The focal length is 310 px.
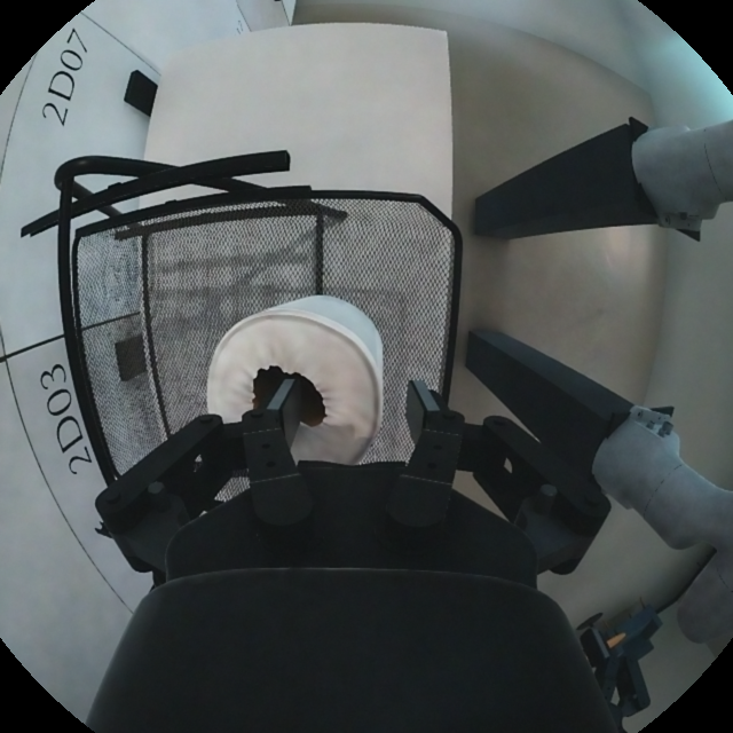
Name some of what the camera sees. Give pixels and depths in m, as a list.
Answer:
- file tray rack [220, 167]: 0.118 m
- black mesh file tray [378, 195]: 0.187 m

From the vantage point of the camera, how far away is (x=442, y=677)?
0.048 feet

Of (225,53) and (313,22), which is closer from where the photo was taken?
(225,53)

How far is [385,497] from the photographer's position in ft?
0.235

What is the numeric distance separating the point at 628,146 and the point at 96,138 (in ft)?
2.405

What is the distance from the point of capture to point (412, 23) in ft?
2.393

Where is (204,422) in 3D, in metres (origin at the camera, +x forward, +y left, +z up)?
(0.099, 0.057, -0.020)

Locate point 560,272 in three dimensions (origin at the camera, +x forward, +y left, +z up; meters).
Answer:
(1.068, -0.788, 0.383)

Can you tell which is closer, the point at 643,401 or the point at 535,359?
the point at 535,359

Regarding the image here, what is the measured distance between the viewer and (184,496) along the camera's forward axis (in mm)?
80

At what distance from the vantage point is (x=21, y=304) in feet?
0.511

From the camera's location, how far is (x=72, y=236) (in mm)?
210

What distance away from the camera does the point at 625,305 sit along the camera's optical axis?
1107mm

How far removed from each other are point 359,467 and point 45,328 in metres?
0.337

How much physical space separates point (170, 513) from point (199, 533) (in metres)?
0.020

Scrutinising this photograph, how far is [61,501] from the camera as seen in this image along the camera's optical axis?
7.66 inches

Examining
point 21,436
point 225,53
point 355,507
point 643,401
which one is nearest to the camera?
point 355,507

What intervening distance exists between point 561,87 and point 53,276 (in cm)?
175.9
